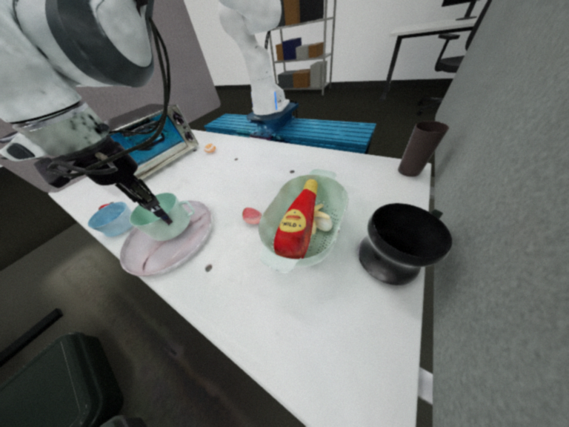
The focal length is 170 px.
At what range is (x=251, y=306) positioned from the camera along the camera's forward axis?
0.36 meters

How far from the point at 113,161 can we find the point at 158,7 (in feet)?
4.25

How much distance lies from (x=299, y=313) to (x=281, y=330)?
4.7 cm

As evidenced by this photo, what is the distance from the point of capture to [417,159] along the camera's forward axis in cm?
50.9

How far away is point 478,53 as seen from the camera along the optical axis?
0.52m

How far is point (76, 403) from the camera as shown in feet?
2.02

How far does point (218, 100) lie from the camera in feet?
4.55

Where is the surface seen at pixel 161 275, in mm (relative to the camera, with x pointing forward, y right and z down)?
(438, -322, 163)

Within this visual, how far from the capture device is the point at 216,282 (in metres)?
0.41

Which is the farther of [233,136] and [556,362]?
[233,136]

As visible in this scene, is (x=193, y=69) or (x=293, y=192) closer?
(x=293, y=192)

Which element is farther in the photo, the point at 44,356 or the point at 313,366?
the point at 44,356

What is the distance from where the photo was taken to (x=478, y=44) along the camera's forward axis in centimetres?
54.7

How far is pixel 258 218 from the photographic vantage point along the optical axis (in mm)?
489

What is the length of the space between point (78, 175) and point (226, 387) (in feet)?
3.01

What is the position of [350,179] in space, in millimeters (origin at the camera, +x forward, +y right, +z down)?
(590, 235, -119)

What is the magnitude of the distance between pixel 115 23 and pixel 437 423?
661 millimetres
